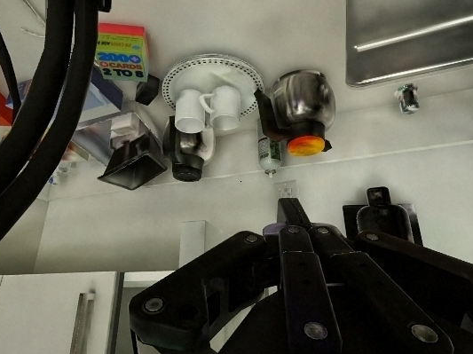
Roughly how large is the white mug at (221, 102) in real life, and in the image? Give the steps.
Physical size ≈ 10.9 cm
Edge pixels: (215, 88), (233, 128)
Size in pixels = √((233 − 215)² + (128 − 88)²) = 44 px
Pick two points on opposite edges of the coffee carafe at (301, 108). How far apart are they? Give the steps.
Physical size ≈ 18.8 cm
Edge pixels: (257, 104), (335, 112)
Size in pixels = √((335 − 257)² + (112 − 104)²) = 78 px
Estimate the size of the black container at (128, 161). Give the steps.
Physical size ≈ 20.3 cm
Edge pixels: (104, 181), (160, 148)
Size in pixels = √((160 − 104)² + (181 − 148)²) = 65 px
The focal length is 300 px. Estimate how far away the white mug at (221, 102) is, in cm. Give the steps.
Depth = focal length × physical size ÷ size in pixels = 300 × 10.9 ÷ 44 = 74.3 cm
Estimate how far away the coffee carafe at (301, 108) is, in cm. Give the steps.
Depth = focal length × physical size ÷ size in pixels = 300 × 18.8 ÷ 78 = 72.3 cm
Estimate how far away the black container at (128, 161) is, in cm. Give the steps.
Depth = focal length × physical size ÷ size in pixels = 300 × 20.3 ÷ 65 = 93.7 cm
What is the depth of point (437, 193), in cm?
75.4
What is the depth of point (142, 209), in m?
1.056
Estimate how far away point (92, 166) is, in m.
1.193
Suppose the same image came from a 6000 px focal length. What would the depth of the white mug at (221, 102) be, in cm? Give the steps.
Depth = focal length × physical size ÷ size in pixels = 6000 × 10.9 ÷ 44 = 1486.4 cm
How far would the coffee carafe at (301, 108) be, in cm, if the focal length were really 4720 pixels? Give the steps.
Depth = focal length × physical size ÷ size in pixels = 4720 × 18.8 ÷ 78 = 1137.6 cm
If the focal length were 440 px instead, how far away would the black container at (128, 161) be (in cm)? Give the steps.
Depth = focal length × physical size ÷ size in pixels = 440 × 20.3 ÷ 65 = 137.4 cm
